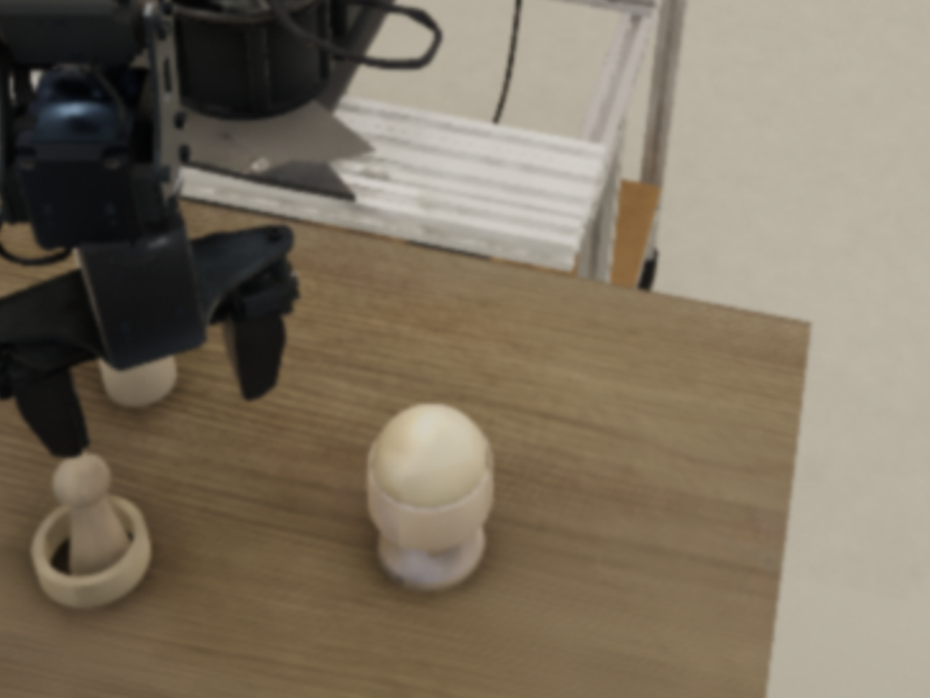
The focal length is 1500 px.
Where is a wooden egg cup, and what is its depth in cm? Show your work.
Position in the image: (425, 561)
Endpoints: (368, 510), (490, 510)
Apparent size = 490 − 368 = 122 px
Physical size ≈ 4.6 cm
Distance from the camera = focal length × physical size / apparent size = 1500 × 4.6 / 122 = 56.6 cm
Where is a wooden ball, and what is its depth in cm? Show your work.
Position in the image: (438, 471)
Endpoints: (373, 456), (485, 456)
Apparent size = 485 − 373 = 112 px
Physical size ≈ 4.1 cm
Distance from the camera = focal length × physical size / apparent size = 1500 × 4.1 / 112 = 54.9 cm
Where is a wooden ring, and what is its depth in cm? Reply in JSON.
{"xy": [52, 584], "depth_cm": 56.2}
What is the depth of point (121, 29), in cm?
40.4
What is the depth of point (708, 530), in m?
0.626
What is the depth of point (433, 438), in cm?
55.2
